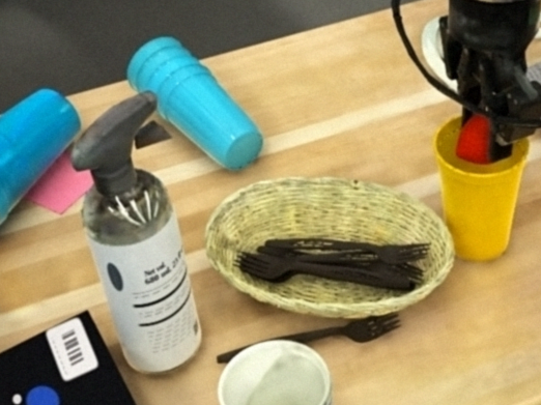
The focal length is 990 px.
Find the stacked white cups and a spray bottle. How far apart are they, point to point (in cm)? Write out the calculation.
Stacked white cups: pixel (293, 371), depth ≈ 76.2 cm
Spray bottle: pixel (146, 296), depth ≈ 79.5 cm
Difference in the image plane ≈ 13.1 cm
Depth difference = 79.5 − 76.2 = 3.3 cm
Straight-line distance = √(difference in the image plane² + depth difference²) = √(13.1² + 3.3²) = 13.5 cm
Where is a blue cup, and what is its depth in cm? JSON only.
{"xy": [3, 145], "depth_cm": 99.3}
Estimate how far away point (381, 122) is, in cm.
111.6
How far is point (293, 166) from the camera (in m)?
1.07
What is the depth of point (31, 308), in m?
0.93
